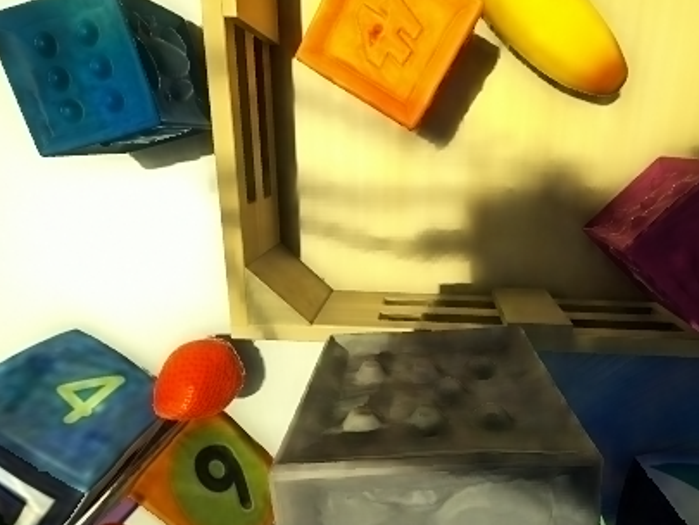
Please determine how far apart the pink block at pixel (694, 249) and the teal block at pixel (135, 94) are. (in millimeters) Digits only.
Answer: 240
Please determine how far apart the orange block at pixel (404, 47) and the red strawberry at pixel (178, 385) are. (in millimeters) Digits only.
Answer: 195
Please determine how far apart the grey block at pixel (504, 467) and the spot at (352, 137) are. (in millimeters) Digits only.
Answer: 189
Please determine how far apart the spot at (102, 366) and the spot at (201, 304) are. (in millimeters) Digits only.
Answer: 64
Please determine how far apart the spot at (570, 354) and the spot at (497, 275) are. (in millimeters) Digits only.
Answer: 68
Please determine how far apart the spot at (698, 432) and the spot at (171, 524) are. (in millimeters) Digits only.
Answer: 297
